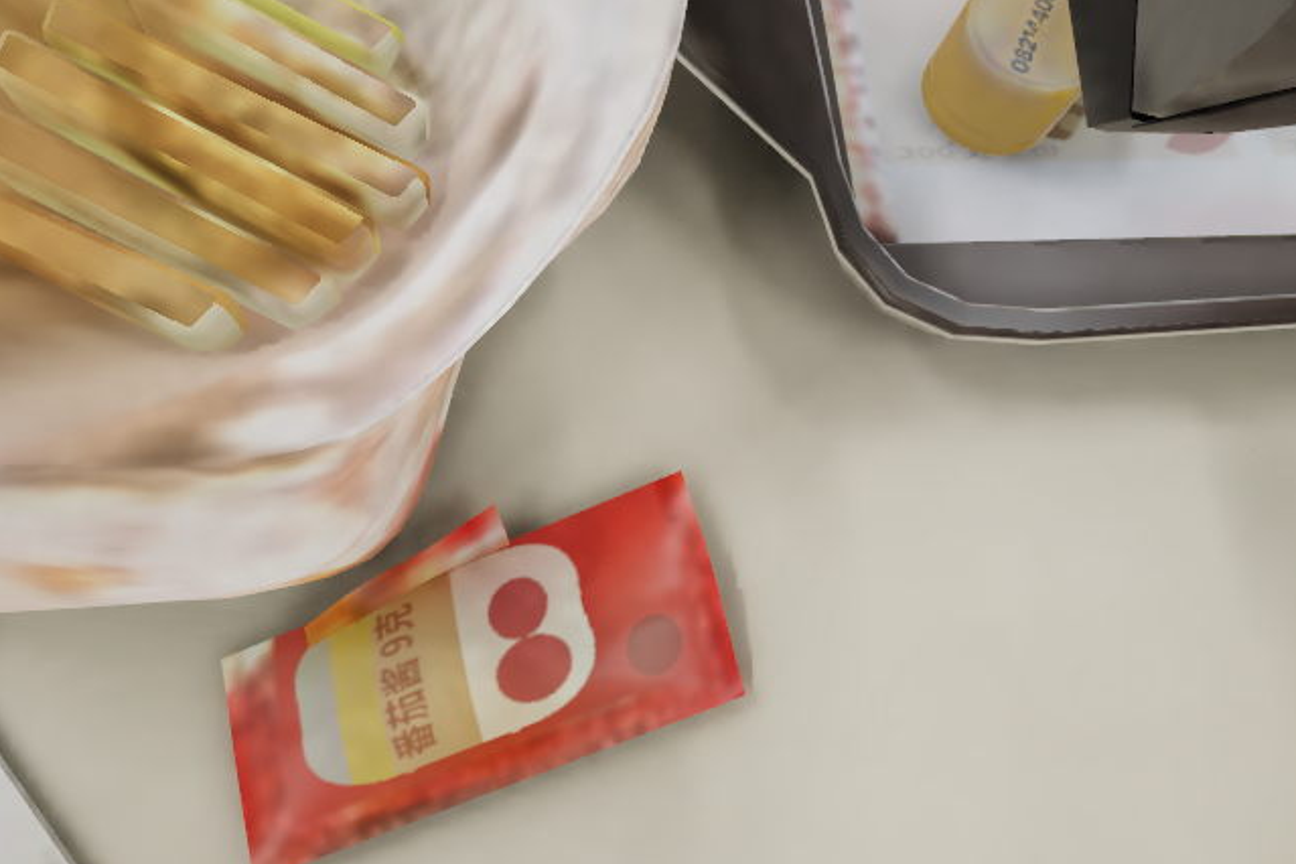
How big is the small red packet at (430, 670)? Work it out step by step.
Real span ≈ 8.1 cm
Opposite edges: (233, 746), (711, 564)
Span in pixels = √((711 − 233)² + (746 − 564)²) = 511 px
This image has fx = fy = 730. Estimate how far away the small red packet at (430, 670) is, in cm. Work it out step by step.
Distance = focal length × real span ÷ span in pixels = 730 × 8.1 ÷ 511 = 11.6 cm
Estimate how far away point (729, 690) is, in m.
0.122
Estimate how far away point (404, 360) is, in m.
0.100
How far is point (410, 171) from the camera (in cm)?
11.3
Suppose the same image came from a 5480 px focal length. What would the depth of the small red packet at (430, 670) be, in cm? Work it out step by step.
Distance = focal length × real span ÷ span in pixels = 5480 × 8.1 ÷ 511 = 86.9 cm
